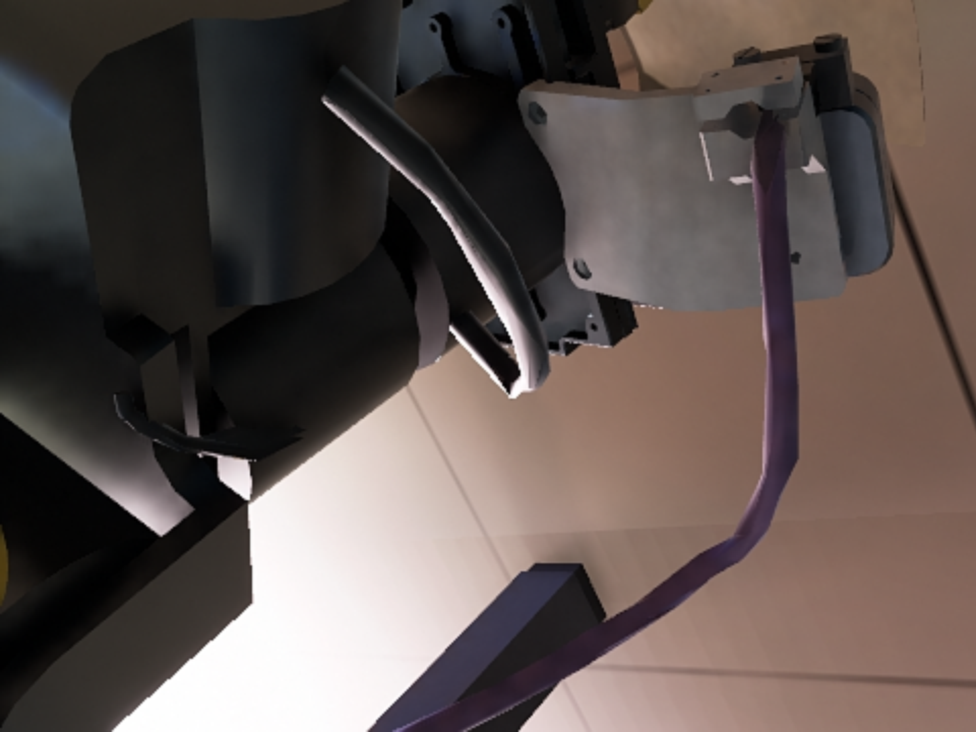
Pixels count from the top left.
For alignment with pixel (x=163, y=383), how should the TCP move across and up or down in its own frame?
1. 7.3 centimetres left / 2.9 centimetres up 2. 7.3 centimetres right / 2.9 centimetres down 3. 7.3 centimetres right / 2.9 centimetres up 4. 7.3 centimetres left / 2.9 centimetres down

4

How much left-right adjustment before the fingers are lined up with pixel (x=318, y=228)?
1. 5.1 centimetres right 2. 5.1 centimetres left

2

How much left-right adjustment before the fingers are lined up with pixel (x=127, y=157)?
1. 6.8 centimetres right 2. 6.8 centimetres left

2

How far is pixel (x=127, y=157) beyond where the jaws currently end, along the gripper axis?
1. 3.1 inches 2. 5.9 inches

1

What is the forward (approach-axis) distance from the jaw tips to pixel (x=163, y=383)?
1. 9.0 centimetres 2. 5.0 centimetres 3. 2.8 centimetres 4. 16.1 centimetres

1

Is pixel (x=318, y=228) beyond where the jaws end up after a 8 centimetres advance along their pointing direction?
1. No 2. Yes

2

